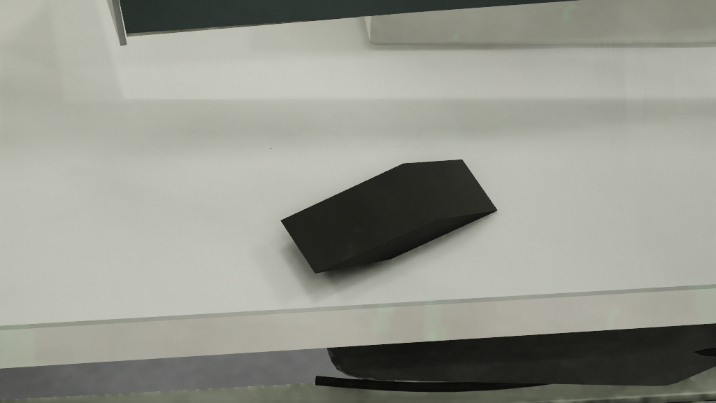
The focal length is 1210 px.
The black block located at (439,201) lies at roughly 0.485 metres from the camera.
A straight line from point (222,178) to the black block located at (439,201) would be 0.095 metres long.
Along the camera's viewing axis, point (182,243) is 0.470 metres out.
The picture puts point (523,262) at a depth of 0.468 metres.
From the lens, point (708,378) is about 0.628 metres away.
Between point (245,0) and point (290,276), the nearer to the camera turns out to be point (290,276).
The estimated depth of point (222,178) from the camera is 0.513 metres.
